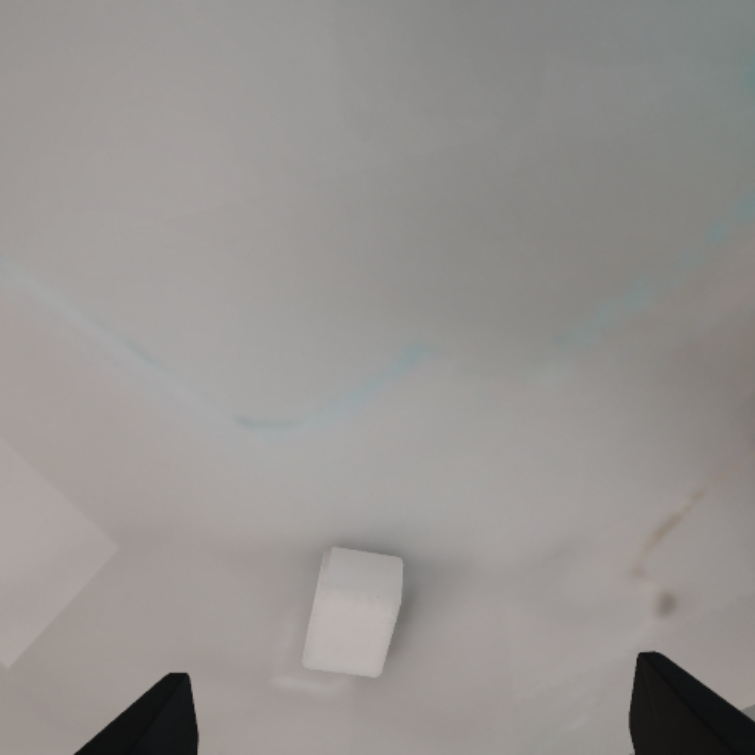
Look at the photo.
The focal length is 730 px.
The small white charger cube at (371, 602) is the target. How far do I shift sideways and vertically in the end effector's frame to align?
0.4 inches left, 4.1 inches down.
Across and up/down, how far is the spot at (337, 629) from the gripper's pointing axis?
1.0 inches left, 4.7 inches down.
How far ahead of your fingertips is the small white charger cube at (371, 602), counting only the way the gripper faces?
Approx. 5.8 inches.
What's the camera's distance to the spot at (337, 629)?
Approx. 11.5 inches.
